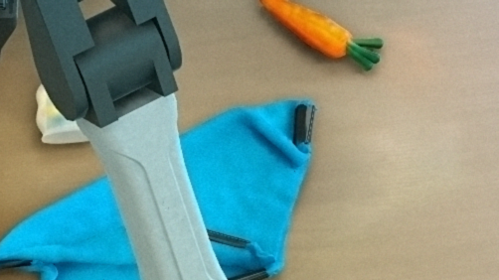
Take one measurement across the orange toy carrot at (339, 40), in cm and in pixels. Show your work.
Actual size ~ 11.0 cm
Endpoints: (270, 12), (379, 57)
Size in the image = sqrt((379 - 270)**2 + (57 - 12)**2) = 118 px
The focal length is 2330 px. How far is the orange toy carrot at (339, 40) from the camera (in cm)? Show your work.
Depth = focal length * actual size / size in the image = 2330 * 11.0 / 118 = 217.2 cm
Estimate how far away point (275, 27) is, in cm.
213.0
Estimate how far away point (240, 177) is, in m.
2.030
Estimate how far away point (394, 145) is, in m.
2.055
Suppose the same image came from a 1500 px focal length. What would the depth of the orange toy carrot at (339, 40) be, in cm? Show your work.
Depth = focal length * actual size / size in the image = 1500 * 11.0 / 118 = 139.8 cm
